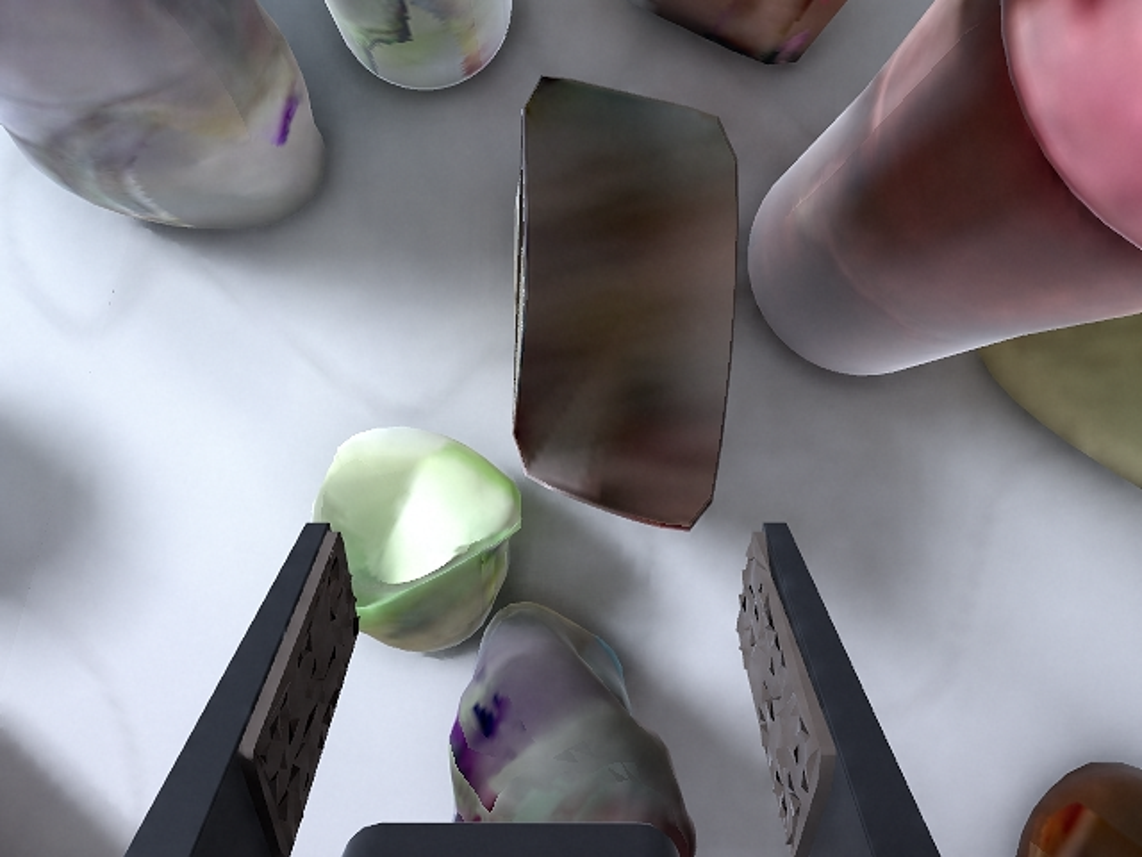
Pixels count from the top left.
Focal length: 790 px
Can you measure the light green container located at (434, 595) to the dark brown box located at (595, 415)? 4.3 in
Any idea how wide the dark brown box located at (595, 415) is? 1.8 in
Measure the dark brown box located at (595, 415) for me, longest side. 3.4 in
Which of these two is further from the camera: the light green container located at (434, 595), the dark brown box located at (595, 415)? the light green container
